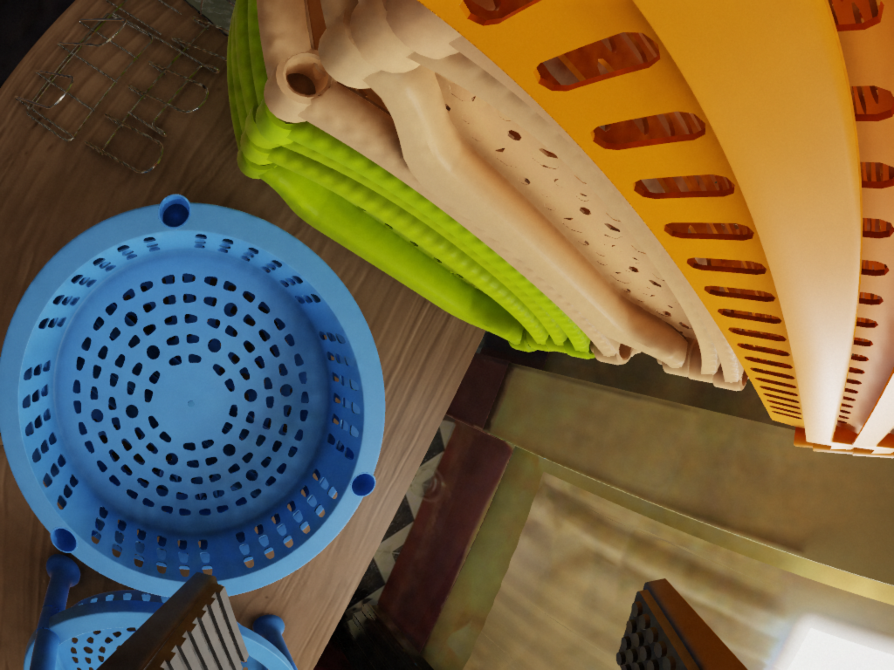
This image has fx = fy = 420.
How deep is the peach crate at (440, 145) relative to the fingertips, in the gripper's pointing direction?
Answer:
10.1 centimeters.
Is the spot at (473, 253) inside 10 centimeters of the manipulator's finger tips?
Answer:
Nope.
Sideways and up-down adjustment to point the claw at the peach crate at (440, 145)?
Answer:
0.1 centimeters right, then 13.2 centimeters up.
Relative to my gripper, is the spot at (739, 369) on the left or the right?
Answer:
Right.
